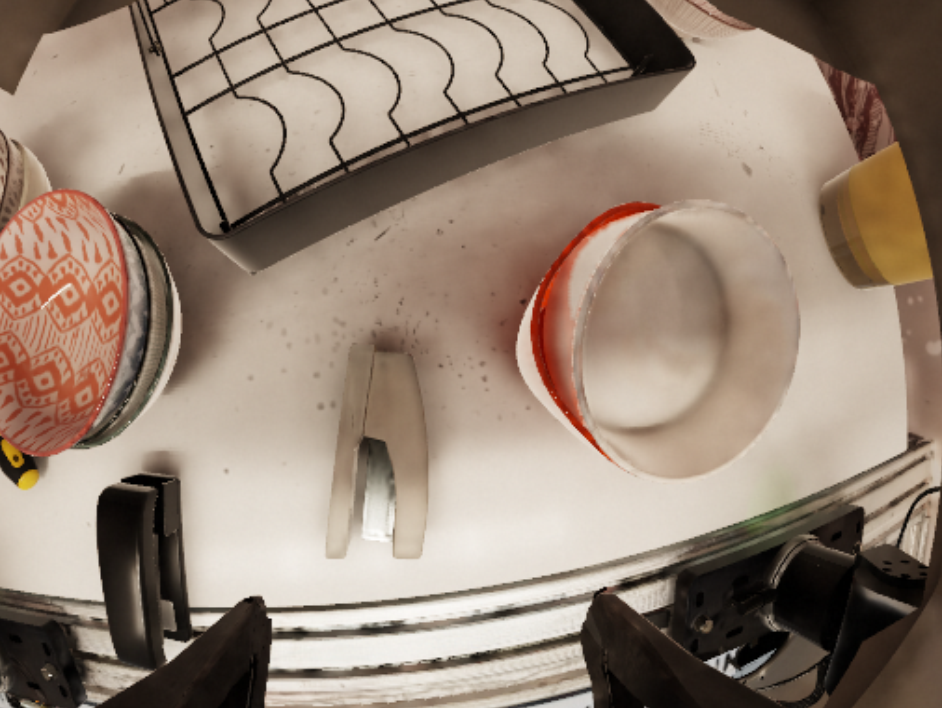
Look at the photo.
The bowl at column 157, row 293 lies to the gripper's left.
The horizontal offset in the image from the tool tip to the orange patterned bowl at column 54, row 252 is 19 cm left.
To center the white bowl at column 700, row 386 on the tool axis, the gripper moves 14 cm right and 1 cm up.
